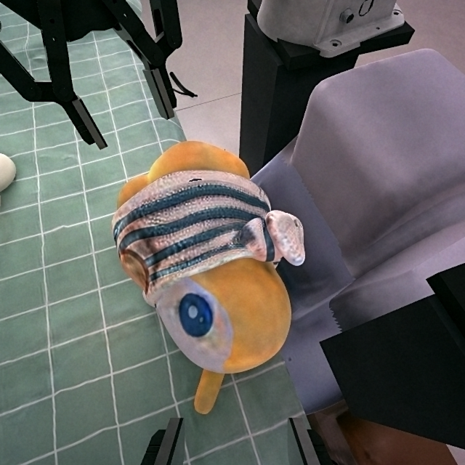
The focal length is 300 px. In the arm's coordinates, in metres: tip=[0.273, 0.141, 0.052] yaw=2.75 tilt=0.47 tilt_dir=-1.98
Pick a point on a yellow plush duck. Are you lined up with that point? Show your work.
Yellow plush duck: pixel (205, 235)
Spot straight below the gripper: (233, 417)
Error right in the picture ≈ -0.019 m
Error up in the picture ≈ 0.109 m
Picture right, in the arm's axes = (cos(yaw), sin(yaw)) = (cos(2.75), sin(2.75)) = (-0.924, 0.382)
Picture up, in the arm's axes = (-sin(yaw), cos(yaw)) = (-0.382, -0.924)
Move = error right * picture right + error up * picture up = -0.019 * (-0.924, 0.382) + 0.109 * (-0.382, -0.924) = (-0.024, -0.108) m
New position = tip + move = (0.273, 0.141) + (-0.024, -0.108) = (0.249, 0.033) m
Length of the move = sqrt((-0.024)^2 + (-0.108)^2) = 0.111 m
Lined up (within 0.02 m)? 0.111 >= 0.02, so no
